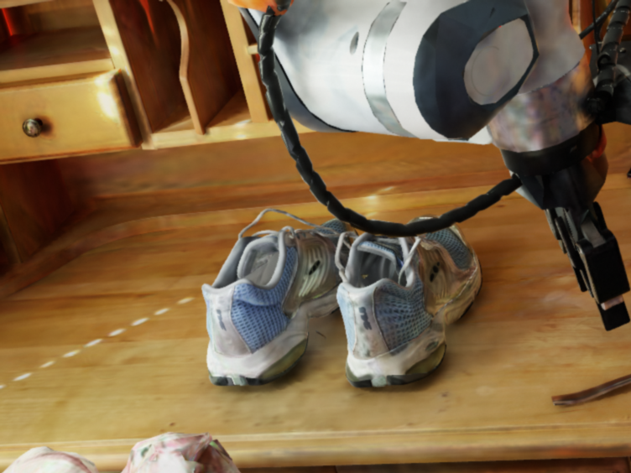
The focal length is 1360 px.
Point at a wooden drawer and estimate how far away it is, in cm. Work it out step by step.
Pixel: (37, 132)
Opposite edges: (63, 75), (72, 154)
Span in pixels = sqrt((72 - 63)^2 + (154 - 75)^2) = 80 px
Actual span ≈ 8.6 cm
Depth = focal length * actual span / span in pixels = 1360 * 8.6 / 80 = 146.2 cm
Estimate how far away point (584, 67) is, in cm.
96.6
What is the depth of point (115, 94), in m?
1.433
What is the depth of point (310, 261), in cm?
131.6
